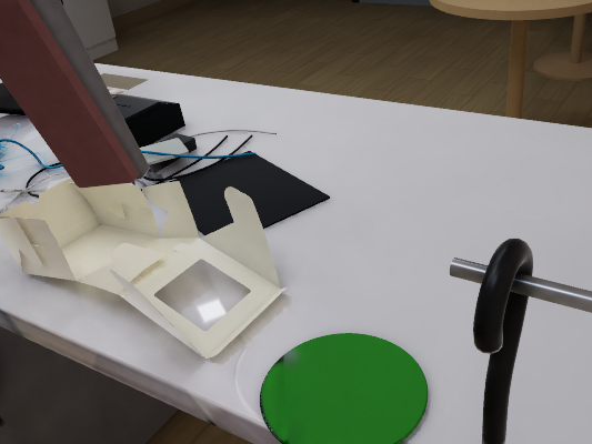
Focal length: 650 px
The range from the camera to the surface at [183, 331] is 0.690m.
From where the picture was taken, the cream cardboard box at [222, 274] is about 0.755m away.
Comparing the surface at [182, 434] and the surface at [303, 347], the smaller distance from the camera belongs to the surface at [303, 347].
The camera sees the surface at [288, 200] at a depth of 0.924m.
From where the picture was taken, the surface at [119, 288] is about 0.719m away.
